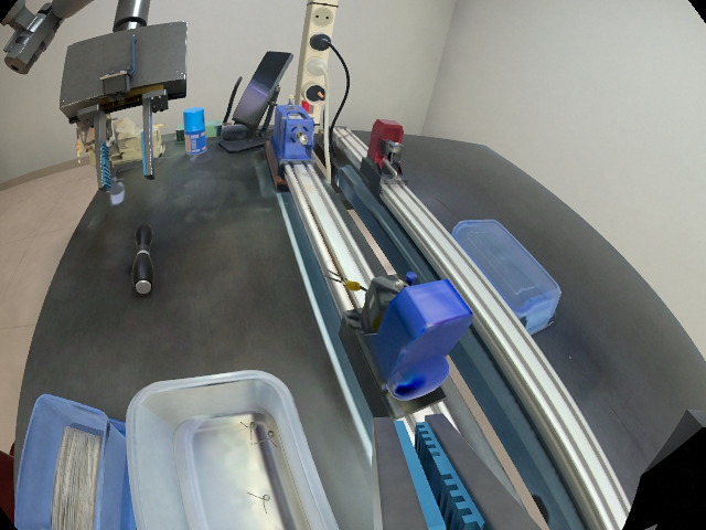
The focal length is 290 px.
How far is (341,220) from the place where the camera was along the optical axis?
0.303m

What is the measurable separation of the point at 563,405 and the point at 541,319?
121mm

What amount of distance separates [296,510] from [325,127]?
0.481 metres

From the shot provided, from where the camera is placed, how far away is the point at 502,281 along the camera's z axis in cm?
28.1

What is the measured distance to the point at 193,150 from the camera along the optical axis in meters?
0.456

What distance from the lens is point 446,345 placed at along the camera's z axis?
148 mm

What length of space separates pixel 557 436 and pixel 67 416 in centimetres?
36.2

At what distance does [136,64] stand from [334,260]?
0.292 m

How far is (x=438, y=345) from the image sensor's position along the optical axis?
14.3 cm

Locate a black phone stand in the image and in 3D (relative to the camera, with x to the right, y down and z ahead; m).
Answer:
[242,141], at (-0.217, -0.240, 0.514)

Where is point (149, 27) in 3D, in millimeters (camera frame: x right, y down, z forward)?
(-218, -255, 187)

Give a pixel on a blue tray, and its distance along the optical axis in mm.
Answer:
[110,483], 98 mm

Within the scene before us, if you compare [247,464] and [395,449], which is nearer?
[395,449]

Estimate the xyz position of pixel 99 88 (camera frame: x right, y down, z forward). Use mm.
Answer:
(-249, -173, 175)

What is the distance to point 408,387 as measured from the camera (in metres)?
0.143

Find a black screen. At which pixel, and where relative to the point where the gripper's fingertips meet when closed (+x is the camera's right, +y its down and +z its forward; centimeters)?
(250, 101), offset (-22.3, -38.7, 43.1)

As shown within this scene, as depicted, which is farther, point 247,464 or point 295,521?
point 247,464

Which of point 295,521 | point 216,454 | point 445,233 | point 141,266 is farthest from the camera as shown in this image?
point 445,233

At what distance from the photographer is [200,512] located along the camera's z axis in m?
0.118

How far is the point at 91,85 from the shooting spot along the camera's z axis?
6.66 inches

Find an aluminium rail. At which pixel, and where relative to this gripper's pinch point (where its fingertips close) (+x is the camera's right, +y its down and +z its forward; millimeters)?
[405,358], offset (9, -10, 62)
